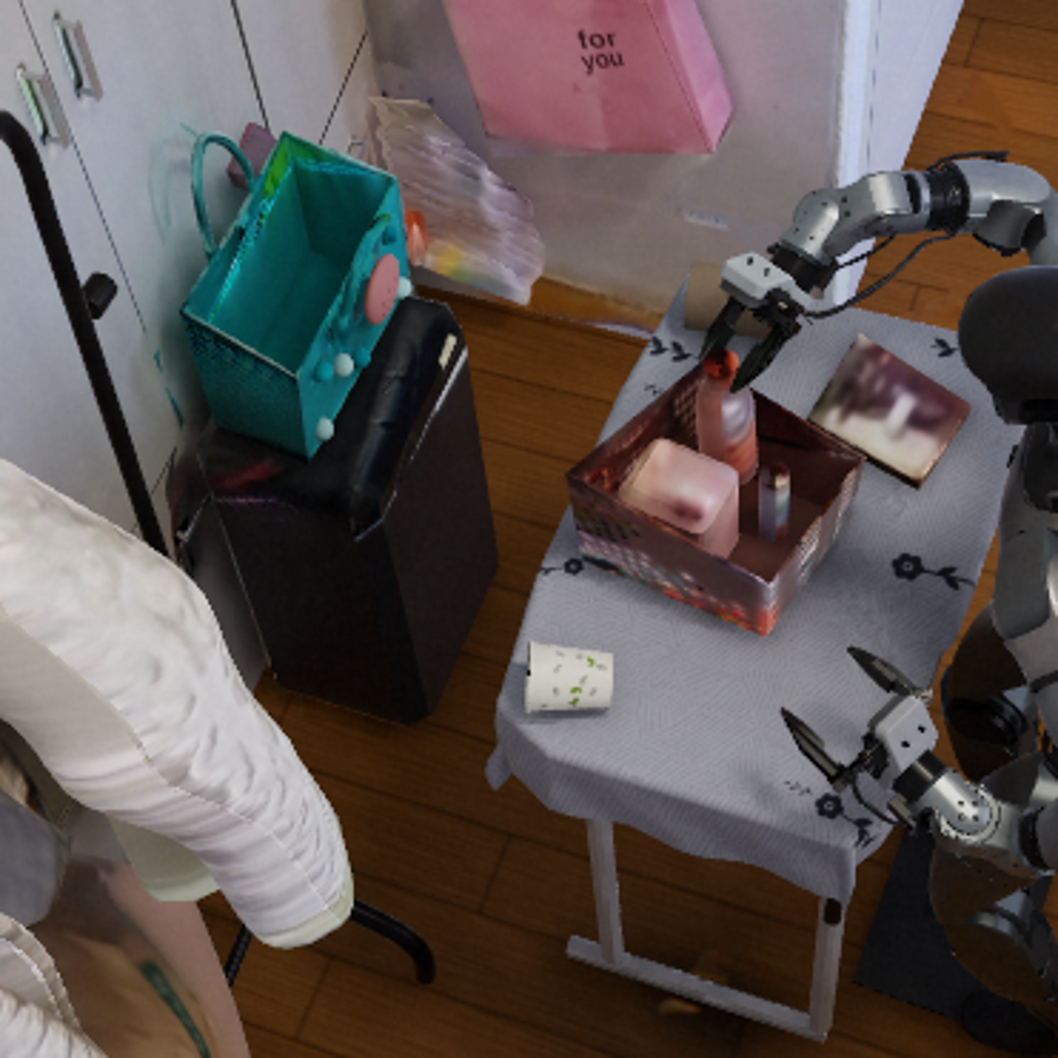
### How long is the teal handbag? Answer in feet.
around 1.2 feet

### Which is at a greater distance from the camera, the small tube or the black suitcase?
The black suitcase sits farther back.

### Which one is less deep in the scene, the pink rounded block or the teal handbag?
It looks like the pink rounded block is nearer.

